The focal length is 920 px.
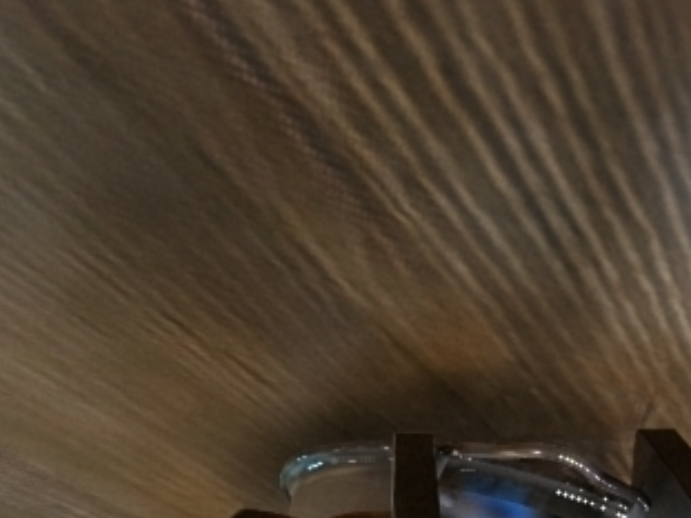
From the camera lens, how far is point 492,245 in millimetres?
151

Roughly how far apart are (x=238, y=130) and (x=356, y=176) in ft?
0.06

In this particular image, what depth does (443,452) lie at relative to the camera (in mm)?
156

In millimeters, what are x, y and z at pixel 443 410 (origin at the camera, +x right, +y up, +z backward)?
(21, -33, -196)

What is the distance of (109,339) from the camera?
16.9 cm

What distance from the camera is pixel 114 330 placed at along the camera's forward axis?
0.17 metres

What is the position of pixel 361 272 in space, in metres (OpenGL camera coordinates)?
(0.002, -0.003, -0.155)

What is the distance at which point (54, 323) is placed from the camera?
0.16m

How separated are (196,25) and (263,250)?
0.145 ft

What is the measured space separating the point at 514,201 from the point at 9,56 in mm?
74

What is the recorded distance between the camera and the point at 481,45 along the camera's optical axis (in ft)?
0.39

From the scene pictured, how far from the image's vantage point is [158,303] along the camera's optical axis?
160mm

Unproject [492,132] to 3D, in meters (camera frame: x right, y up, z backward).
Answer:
(0.020, 0.017, -0.130)

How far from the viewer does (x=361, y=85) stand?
0.403 feet

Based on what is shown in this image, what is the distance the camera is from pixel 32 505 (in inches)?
9.08
